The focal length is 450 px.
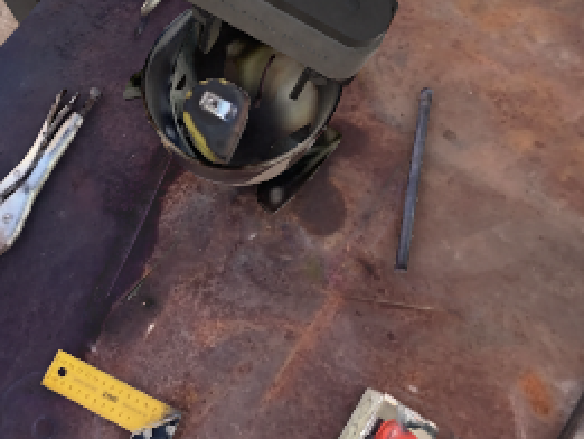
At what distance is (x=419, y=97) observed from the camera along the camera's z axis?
1.880 feet

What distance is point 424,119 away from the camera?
0.552 m

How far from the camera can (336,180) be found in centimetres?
53.1

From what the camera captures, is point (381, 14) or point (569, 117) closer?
point (381, 14)

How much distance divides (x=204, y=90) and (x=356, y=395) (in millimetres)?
348

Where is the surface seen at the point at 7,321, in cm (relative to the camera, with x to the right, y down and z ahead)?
(-30.7, 11.0, 43.5)

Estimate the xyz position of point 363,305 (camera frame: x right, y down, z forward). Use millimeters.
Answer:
(71, 92, 498)

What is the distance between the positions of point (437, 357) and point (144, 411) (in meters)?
0.305

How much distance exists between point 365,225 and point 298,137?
121 mm

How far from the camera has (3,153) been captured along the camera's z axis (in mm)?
481

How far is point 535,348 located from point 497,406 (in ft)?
0.238

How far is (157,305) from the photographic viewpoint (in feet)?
1.523

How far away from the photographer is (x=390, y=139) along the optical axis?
21.79 inches

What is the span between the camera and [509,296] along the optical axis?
1.717 ft

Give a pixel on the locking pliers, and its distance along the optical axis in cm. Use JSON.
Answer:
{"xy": [34, 175], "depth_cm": 46.5}

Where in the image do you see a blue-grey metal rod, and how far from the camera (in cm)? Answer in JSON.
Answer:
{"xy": [410, 225], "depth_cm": 51.6}

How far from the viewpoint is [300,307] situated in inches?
19.18

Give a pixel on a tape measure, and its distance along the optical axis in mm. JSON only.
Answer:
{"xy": [218, 135], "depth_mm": 452}

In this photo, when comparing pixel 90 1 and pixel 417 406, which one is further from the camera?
pixel 90 1

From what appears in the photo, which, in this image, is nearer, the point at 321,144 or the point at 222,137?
the point at 222,137
